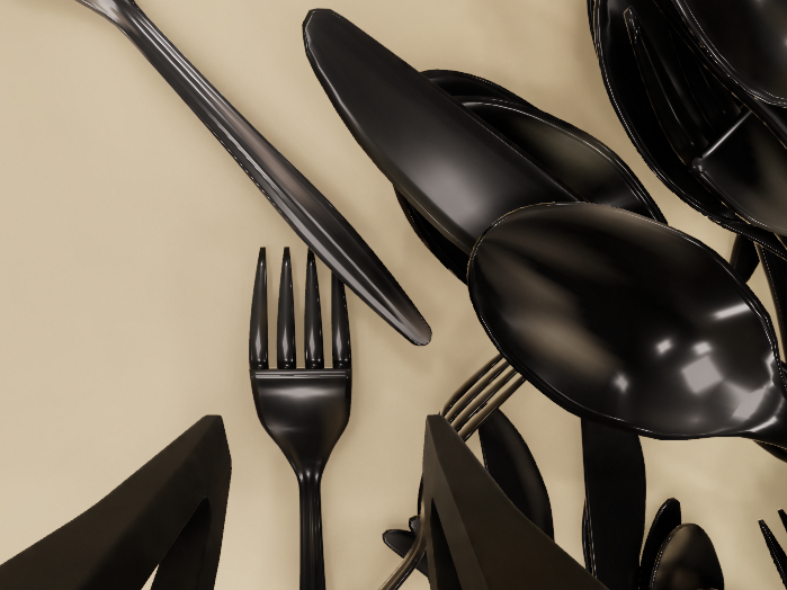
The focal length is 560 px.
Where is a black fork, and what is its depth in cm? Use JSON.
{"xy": [316, 398], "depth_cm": 13.0}
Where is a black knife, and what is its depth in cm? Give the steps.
Position in the image: (370, 100)
Edge pixels: (390, 182), (454, 99)
Apparent size = √((454 - 390)² + (182 - 99)²) = 105 px
True size ≈ 1.3 cm
Depth = focal length · true size / apparent size = 560 · 1.3 / 105 = 6.9 cm
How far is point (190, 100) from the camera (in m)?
0.109
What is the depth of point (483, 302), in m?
0.079
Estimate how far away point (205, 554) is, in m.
0.092
